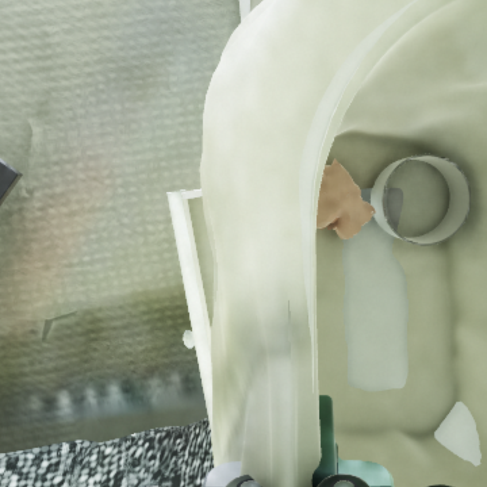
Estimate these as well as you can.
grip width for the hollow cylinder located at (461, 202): 6.1 centimeters.
